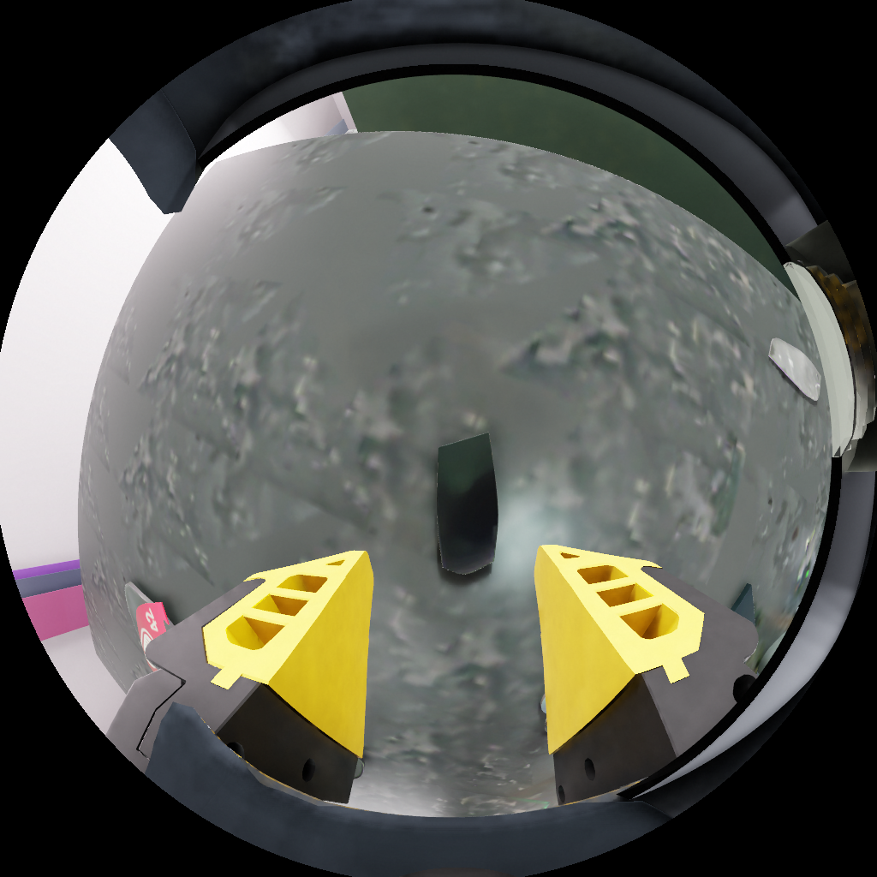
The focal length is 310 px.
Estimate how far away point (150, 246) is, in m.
0.628
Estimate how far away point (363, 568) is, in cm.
8.4
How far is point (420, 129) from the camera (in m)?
0.331
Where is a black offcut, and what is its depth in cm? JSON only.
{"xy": [474, 510], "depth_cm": 12.9}
